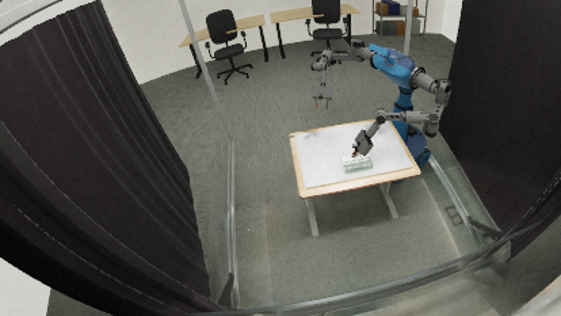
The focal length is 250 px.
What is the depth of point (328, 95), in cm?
170.9
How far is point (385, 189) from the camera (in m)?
2.070
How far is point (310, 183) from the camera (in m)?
1.542
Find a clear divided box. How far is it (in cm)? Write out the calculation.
Location: (350, 163)
Endpoints: (341, 164), (372, 161)
Apparent size = √((372 - 341)² + (164 - 161)²) = 31 px
Actual size ≈ 19.7 cm
Depth = focal length · actual size / apparent size = 250 · 19.7 / 31 = 158.9 cm
